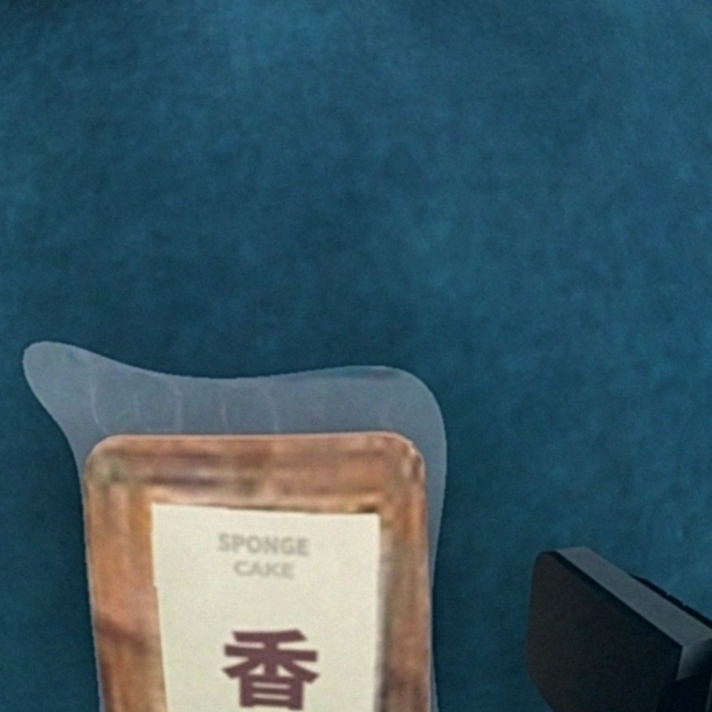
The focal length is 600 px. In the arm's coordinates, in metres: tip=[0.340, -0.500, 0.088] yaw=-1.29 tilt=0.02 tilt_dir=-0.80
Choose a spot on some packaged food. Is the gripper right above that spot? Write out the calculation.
Packaged food: pixel (296, 561)
Spot straight below the gripper: (259, 557)
Gap right in the picture ≈ 0.007 m
Gap up in the picture ≈ -0.001 m
Picture right, in the arm's axes = (cos(yaw), sin(yaw)) = (cos(-1.29), sin(-1.29)) = (0.277, -0.961)
Picture up, in the arm's axes = (-sin(yaw), cos(yaw)) = (0.961, 0.277)
Move = gap right · picture right + gap up · picture up = 0.007 · (0.277, -0.961) + (-0.001) · (0.961, 0.277) = (0.001, -0.007) m
New position = tip + move = (0.340, -0.500) + (0.001, -0.007) = (0.341, -0.507) m
Distance to move = √(0.001² + (-0.007)²) = 0.007 m
Lined up (within 0.02 m)? 0.007 < 0.02, so yes
